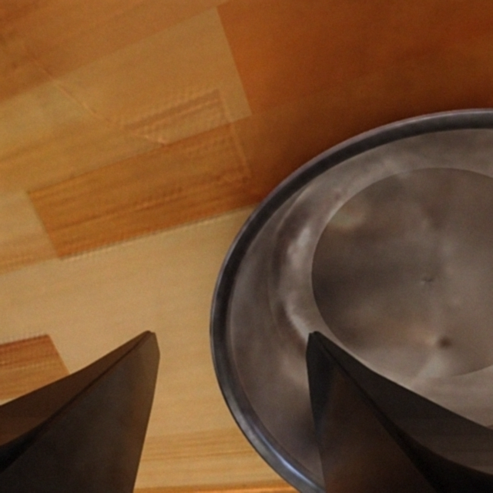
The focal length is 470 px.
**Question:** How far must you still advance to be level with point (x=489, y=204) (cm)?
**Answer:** 3.1 centimetres

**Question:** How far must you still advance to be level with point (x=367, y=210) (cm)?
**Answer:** 3.7 centimetres

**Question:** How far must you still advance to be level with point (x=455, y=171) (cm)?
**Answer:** 3.7 centimetres

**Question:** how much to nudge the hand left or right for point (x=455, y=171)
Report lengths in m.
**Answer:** right 0.064 metres

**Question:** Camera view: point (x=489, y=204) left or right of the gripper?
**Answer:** right

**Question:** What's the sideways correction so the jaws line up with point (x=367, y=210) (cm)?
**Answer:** right 4.2 centimetres

